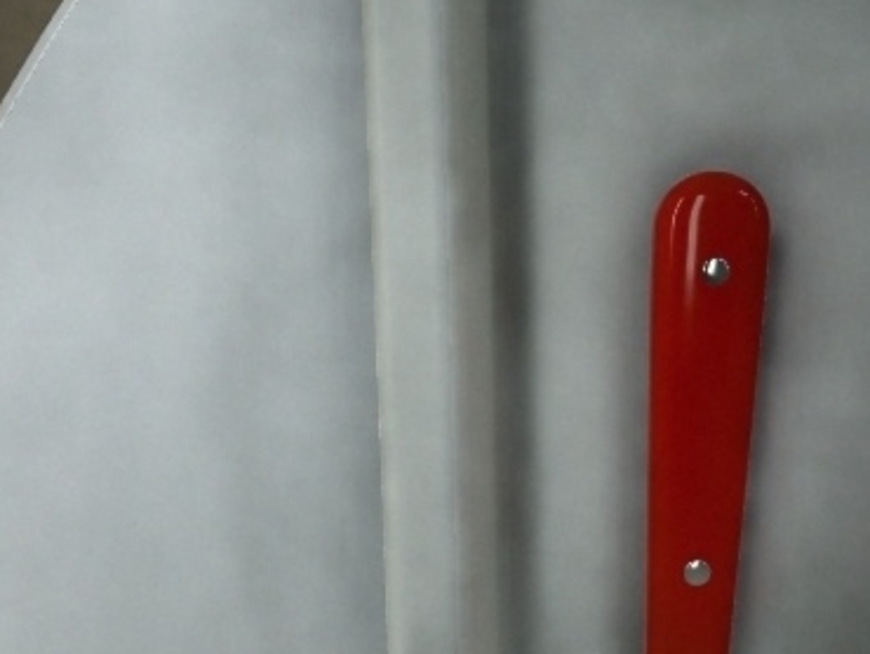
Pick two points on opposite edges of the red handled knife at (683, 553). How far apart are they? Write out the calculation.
Physical size ≈ 1.6 cm
Edge pixels: (644, 551), (740, 556)
Size in the image = sqrt((740 - 644)^2 + (556 - 551)^2) = 96 px
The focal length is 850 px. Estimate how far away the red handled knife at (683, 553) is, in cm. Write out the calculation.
Depth = focal length * physical size / size in the image = 850 * 1.6 / 96 = 14.2 cm
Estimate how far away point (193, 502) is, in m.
0.159
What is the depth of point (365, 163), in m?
0.150
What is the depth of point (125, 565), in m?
0.161
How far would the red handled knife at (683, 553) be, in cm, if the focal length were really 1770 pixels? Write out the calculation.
Depth = focal length * physical size / size in the image = 1770 * 1.6 / 96 = 29.5 cm
